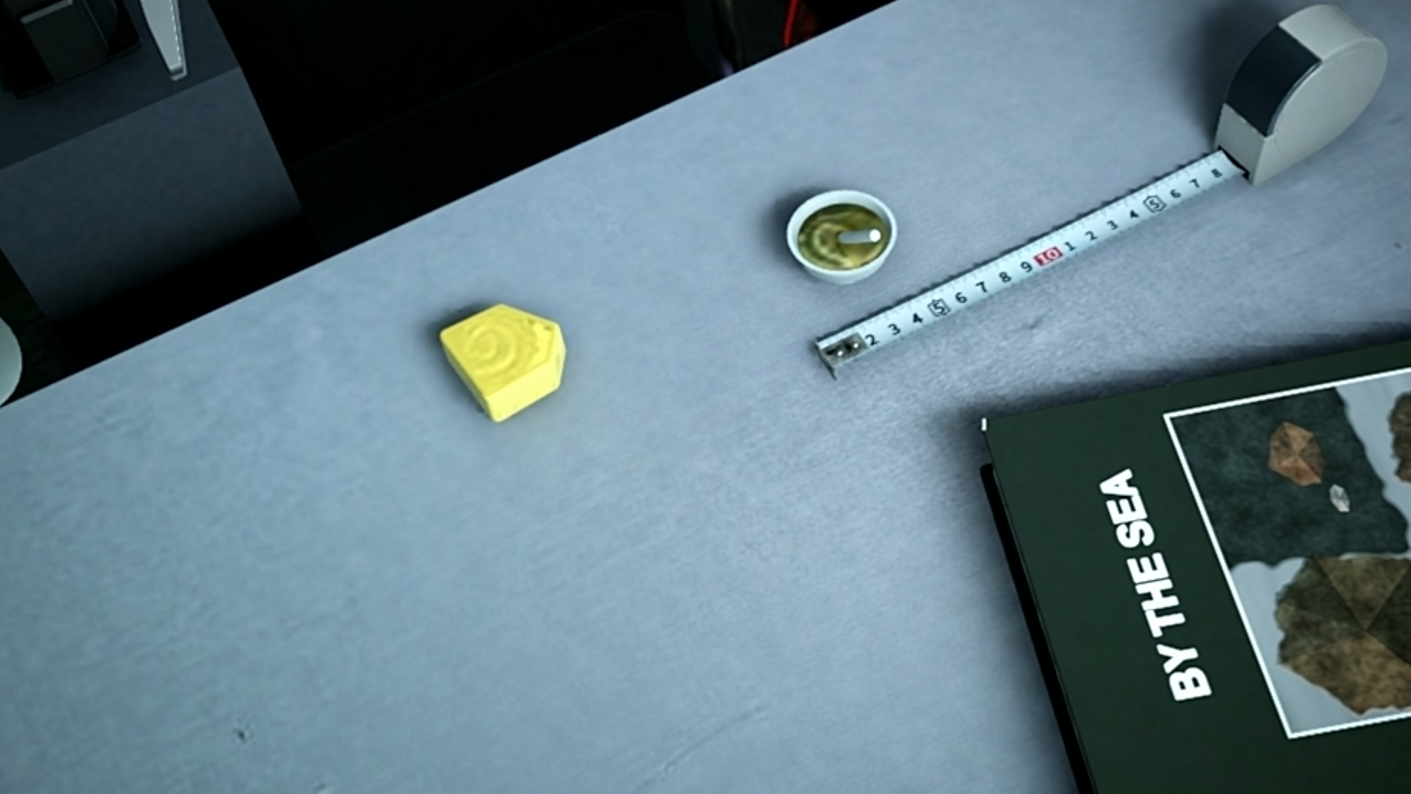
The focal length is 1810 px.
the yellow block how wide Around 1.7 in.
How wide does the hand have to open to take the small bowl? Around 1.7 in.
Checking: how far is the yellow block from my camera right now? Around 27.8 in.
